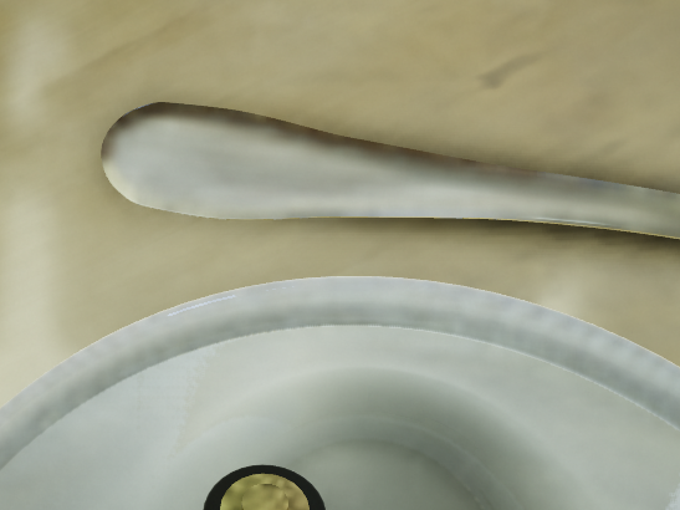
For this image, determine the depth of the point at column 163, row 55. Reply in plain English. The point at column 163, row 55 sits 0.168 m from the camera.
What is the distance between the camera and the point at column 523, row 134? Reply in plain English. The point at column 523, row 134 lies at roughly 0.161 m from the camera.
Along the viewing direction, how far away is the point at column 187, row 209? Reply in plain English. The distance from the camera to the point at column 187, row 209 is 0.159 m.
